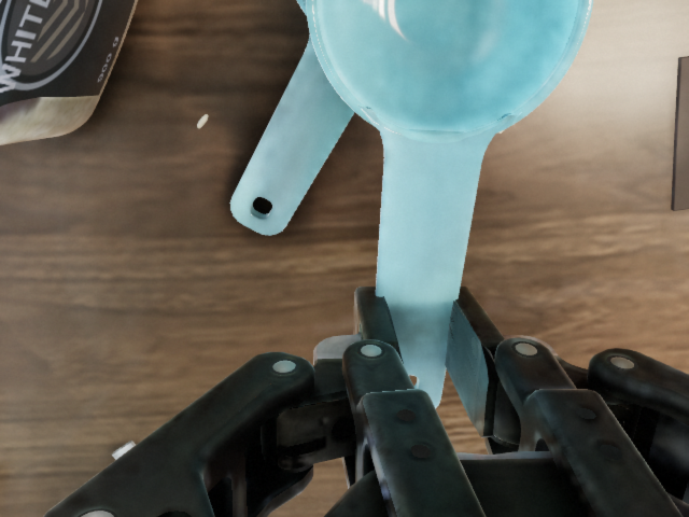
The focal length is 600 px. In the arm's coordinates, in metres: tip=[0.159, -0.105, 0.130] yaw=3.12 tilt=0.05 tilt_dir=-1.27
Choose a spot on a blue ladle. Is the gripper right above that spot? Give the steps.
Blue ladle: at (282, 159)
Going straight down, the gripper lands at: (383, 253)
Error right in the image: about -0.038 m
Error up in the image: about 0.037 m
Image right, in the arm's axes = (cos(yaw), sin(yaw)) = (cos(3.12), sin(3.12)) = (-1.000, 0.022)
Image up, in the arm's axes = (-sin(yaw), cos(yaw)) = (-0.022, -1.000)
Move = error right * image right + error up * image up = -0.038 * (-1.000, 0.022) + 0.037 * (-0.022, -1.000) = (0.037, -0.038) m
New position = tip + move = (0.159, -0.105) + (0.037, -0.038) = (0.196, -0.143) m
Length of the move = sqrt(0.037^2 + (-0.038)^2) = 0.053 m
Lined up (within 0.02 m)? 0.053 >= 0.02, so no
